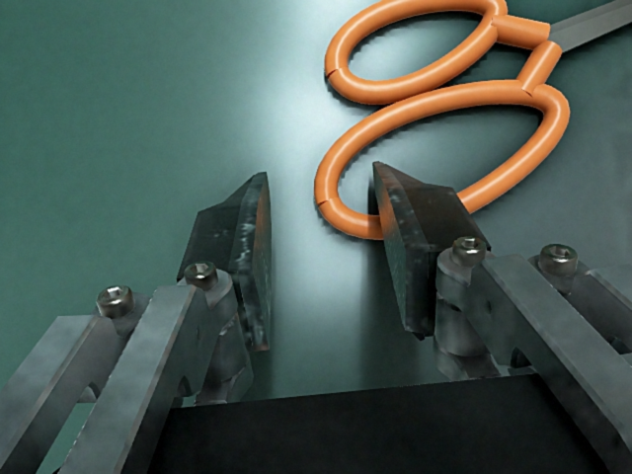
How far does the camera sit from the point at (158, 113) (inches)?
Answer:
Roughly 5.9 in.
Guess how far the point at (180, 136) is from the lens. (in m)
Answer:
0.149 m.
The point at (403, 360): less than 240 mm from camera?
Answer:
Yep
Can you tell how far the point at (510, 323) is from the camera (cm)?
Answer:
6.1 cm, roughly.
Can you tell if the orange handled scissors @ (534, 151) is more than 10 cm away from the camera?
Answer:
Yep
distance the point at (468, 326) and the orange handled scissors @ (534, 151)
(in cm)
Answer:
My estimate is 8.2 cm.
